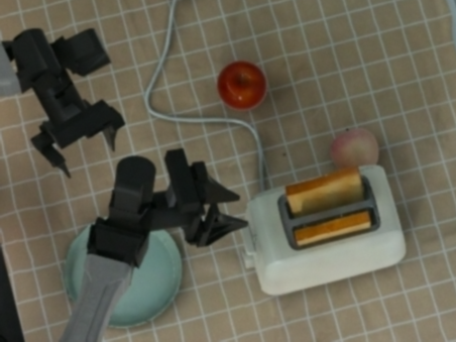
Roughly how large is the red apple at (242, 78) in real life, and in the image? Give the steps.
Real size ≈ 7.9 cm
Endpoints: (242, 60), (242, 110)
Size in the image = 110 − 60 = 50 px
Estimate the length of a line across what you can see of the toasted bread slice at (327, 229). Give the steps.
Real size ≈ 11.4 cm
Endpoints: (295, 238), (370, 218)
Size in the image = √((370 − 295)² + (238 − 218)²) = 78 px
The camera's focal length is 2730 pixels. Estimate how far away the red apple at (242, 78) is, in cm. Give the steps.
Distance = focal length × real size / size in the image = 2730 × 7.9 / 50 = 431.3 cm
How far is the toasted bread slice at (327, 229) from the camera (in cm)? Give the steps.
Distance = focal length × real size / size in the image = 2730 × 11.4 / 78 = 399.0 cm
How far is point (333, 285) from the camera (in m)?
4.249
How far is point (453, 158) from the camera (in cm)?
433.2
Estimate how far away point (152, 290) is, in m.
4.235
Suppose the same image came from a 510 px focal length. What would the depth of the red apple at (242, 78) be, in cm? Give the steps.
Distance = focal length × real size / size in the image = 510 × 7.9 / 50 = 80.6 cm
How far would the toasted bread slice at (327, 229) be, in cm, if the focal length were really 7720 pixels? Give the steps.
Distance = focal length × real size / size in the image = 7720 × 11.4 / 78 = 1128.3 cm
